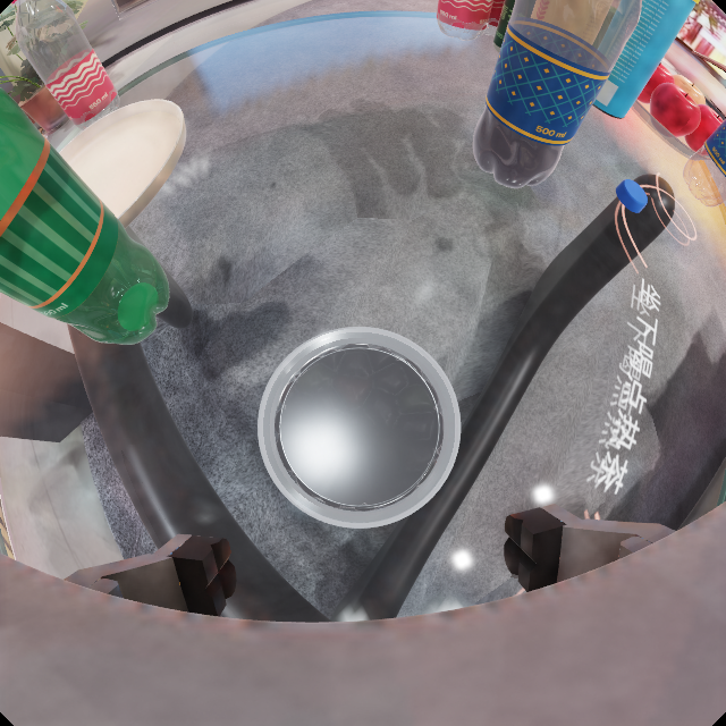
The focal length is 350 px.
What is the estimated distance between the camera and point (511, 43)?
11.8 centimetres

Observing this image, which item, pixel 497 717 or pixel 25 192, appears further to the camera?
pixel 25 192

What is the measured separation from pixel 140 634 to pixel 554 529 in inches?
3.27

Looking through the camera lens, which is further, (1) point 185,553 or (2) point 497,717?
(1) point 185,553

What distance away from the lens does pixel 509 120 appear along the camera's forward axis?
16.0 cm

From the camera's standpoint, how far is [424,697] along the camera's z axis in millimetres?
21

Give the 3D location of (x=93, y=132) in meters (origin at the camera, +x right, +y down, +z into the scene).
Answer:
(-0.284, -0.243, 0.228)

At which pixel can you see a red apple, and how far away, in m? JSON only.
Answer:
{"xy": [665, 114], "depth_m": 0.218}

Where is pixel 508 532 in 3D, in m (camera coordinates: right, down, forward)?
(0.040, 0.046, 0.081)

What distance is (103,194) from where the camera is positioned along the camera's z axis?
0.219m

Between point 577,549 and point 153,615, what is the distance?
3.33 inches

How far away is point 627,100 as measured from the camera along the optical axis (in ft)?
0.743

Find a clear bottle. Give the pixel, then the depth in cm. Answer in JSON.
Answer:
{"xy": [516, 121], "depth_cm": 15.7}

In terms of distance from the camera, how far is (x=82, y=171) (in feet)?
0.754

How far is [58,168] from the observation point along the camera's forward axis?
8.3cm

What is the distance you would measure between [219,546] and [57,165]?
0.150 metres

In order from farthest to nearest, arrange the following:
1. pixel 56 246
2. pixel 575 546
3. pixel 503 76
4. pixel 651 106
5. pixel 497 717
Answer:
pixel 651 106 > pixel 503 76 > pixel 56 246 > pixel 575 546 > pixel 497 717

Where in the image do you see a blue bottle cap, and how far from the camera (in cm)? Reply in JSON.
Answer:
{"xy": [626, 192], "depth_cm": 21.2}

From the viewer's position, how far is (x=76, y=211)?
0.321ft
